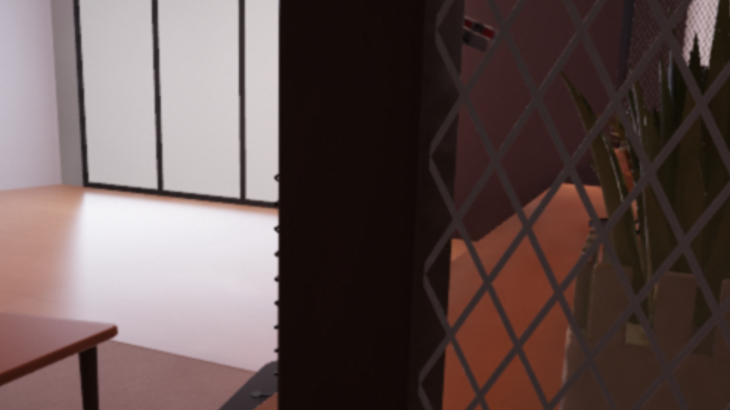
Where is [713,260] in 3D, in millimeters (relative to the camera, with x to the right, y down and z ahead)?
(97, 15, 151)

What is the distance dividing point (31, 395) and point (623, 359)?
7.197 ft

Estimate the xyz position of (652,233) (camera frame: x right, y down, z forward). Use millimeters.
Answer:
(79, 8, 152)

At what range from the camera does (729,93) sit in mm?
151

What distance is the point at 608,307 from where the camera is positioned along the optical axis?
14.9 cm

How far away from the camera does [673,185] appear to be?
16.0cm

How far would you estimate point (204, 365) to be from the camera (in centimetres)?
218.1

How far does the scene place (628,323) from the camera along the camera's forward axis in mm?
162

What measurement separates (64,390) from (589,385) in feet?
7.141

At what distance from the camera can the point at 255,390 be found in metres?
1.463

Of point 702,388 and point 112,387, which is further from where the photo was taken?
point 112,387

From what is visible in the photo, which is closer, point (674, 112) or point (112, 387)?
point (674, 112)

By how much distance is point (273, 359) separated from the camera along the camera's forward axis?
7.379ft

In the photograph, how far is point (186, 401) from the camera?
191.1 centimetres

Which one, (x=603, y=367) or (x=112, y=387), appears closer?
(x=603, y=367)

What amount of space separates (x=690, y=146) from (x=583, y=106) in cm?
3.0

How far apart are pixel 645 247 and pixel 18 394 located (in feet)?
7.285

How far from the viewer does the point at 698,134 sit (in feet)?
0.458

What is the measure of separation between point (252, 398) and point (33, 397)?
3.085 ft

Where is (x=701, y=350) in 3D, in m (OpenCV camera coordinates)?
(0.088, 0.038, 0.143)

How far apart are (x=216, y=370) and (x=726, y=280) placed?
216.3 centimetres
